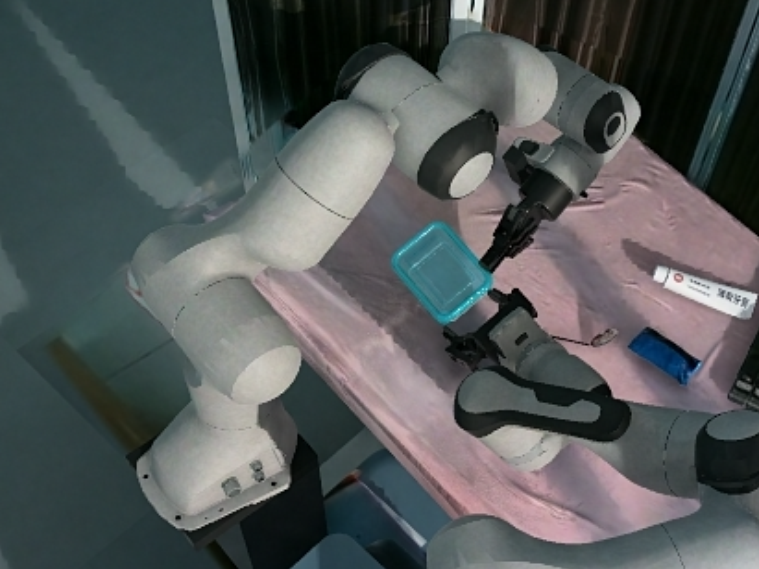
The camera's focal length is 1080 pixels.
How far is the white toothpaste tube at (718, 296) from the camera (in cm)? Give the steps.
True span ≈ 15.8 cm
Edges: (664, 278), (753, 308)
Span in the image = √((753 - 664)² + (308 - 278)²) = 94 px
Distance from the camera = focal length · true span / span in the image = 1080 · 15.8 / 94 = 181.5 cm
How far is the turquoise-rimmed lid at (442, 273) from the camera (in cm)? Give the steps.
True span ≈ 14.3 cm
Edges: (413, 238), (470, 305)
Span in the image = √((470 - 413)² + (305 - 238)²) = 88 px
Distance from the camera = focal length · true span / span in the image = 1080 · 14.3 / 88 = 175.5 cm
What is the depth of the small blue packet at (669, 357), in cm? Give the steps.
True span ≈ 10.5 cm
Edges: (637, 336), (692, 373)
Span in the image = √((692 - 637)² + (373 - 336)²) = 66 px
Distance from the camera = focal length · true span / span in the image = 1080 · 10.5 / 66 = 171.8 cm
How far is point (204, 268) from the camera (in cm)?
122.8
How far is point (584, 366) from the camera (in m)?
1.486
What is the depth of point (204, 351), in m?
1.206
